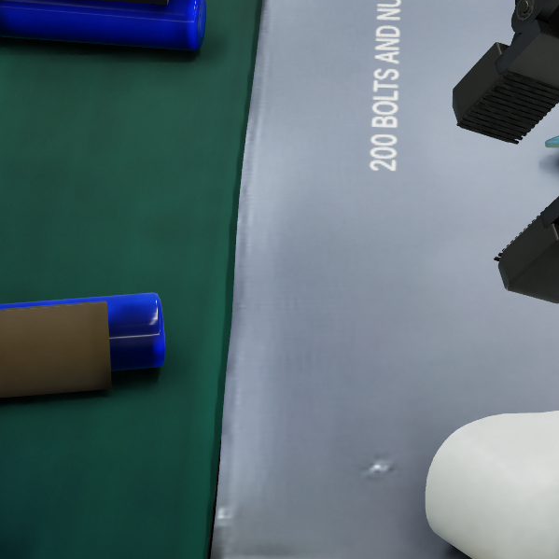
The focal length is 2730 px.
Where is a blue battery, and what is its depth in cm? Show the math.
Location: (57, 340)
Edges: (77, 298), (84, 390)
Size in the image = √((84 - 77)² + (390 - 298)²) = 92 px
Physical size ≈ 2.2 cm
Distance from the camera = focal length · physical size / size in the image = 2730 · 2.2 / 92 = 65.3 cm
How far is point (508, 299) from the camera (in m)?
0.67
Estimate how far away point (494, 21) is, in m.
0.80
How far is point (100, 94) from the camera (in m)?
0.77
